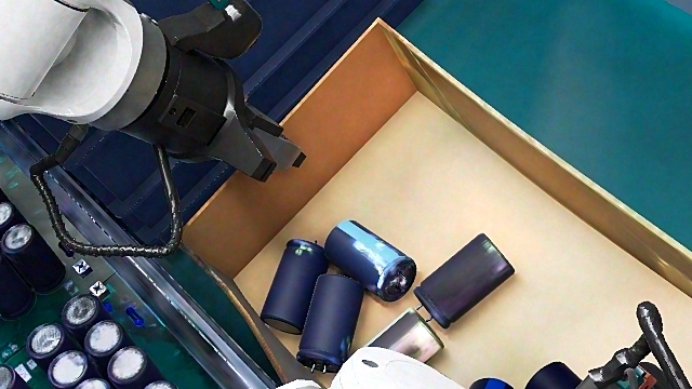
The dark capacitor at (448,282) and the surface at (268,16): which of them is farther from the lens? Answer in a sentence. Comparing how far the dark capacitor at (448,282) and the surface at (268,16) are from the camera, the farther is the surface at (268,16).
Kindly provide the distance between the surface at (268,16) and the surface at (621,210). Answer in a sentence. The surface at (268,16) and the surface at (621,210) are 0.395 m apart.
In terms of distance from the camera, by what margin does the surface at (140,381) exceed the surface at (133,11)? Answer in a sentence. The camera's distance to the surface at (140,381) is greater than its distance to the surface at (133,11) by 0.208 m.
Ranking the surface at (3,300) and the surface at (621,210) by distance from the camera, which comes out farther? Answer in a sentence. Looking at the surface at (3,300) and the surface at (621,210), the one further back is the surface at (3,300).
